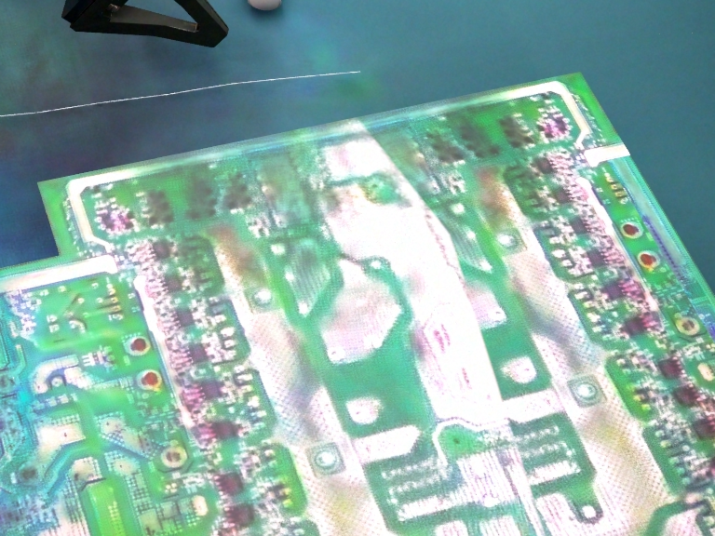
1. Range to the spot at pixel (636, 495)?
approx. 69.0 centimetres
2. Range to the spot at pixel (102, 73)?
approx. 95.5 centimetres
3. Range to the spot at pixel (463, 62)?
approx. 98.4 centimetres
4. Range to the spot at pixel (505, 506)?
approx. 68.1 centimetres
